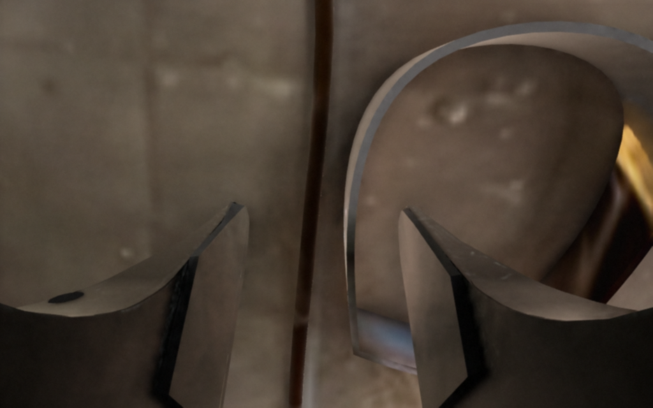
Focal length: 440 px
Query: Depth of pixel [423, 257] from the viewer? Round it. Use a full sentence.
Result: The estimated depth of pixel [423, 257] from the camera is 11 cm.
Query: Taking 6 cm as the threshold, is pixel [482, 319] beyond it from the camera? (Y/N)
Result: Y.
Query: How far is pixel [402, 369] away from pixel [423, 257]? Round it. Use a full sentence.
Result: As the crow flies, pixel [402, 369] to pixel [423, 257] is 6 cm.
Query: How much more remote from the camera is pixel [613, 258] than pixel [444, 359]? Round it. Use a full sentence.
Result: Pixel [613, 258] is farther from the camera than pixel [444, 359] by 5 cm.
